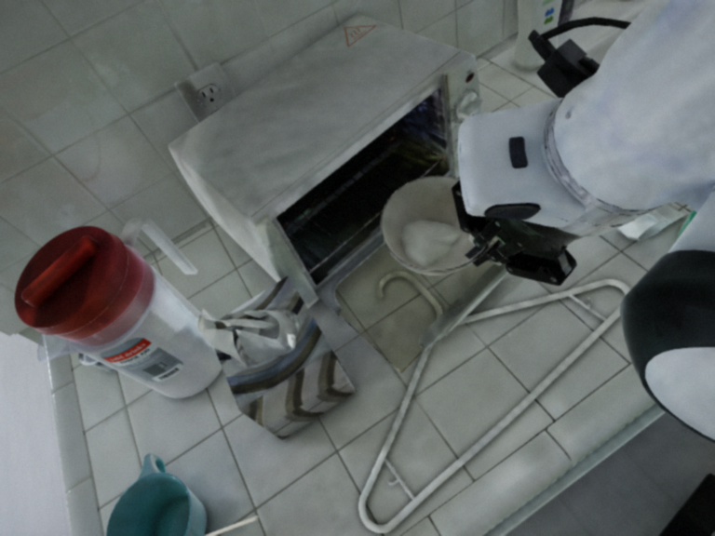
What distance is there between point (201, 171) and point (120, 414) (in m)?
0.356

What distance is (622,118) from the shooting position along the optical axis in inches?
8.34

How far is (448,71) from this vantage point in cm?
55.2

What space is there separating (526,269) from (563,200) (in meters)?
0.160

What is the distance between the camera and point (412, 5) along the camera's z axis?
28.97 inches

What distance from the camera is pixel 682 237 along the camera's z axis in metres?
0.203

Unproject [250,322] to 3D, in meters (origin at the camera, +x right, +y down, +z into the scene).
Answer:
(-0.111, 0.057, 0.466)

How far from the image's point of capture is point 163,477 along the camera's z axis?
500 millimetres

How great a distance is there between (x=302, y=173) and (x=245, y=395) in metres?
0.246

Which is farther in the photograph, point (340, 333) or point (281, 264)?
point (340, 333)

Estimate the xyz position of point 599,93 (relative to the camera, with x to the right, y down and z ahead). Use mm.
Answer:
(121, -87, 224)

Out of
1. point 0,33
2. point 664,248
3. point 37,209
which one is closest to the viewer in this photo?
point 0,33

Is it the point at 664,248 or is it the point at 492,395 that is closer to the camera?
the point at 492,395

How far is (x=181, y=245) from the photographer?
77.8 cm

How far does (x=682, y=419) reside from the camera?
194 mm

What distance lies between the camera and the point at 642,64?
0.640 feet

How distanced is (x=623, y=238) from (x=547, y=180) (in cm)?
41.2
